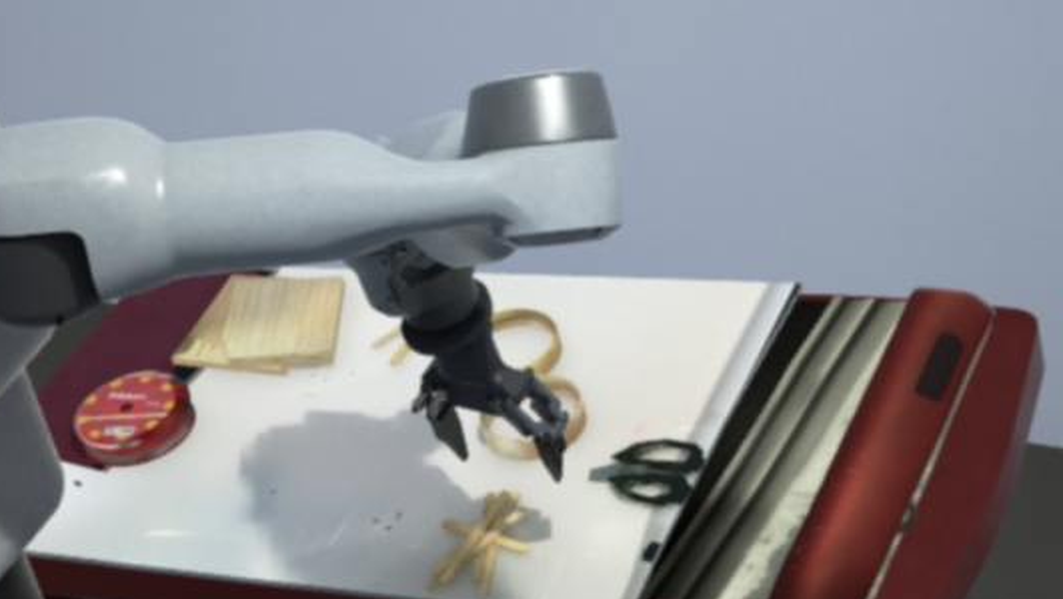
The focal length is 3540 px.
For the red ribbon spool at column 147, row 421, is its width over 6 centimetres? Yep.
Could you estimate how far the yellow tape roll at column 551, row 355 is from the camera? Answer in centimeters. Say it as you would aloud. Three hundred twelve centimetres.
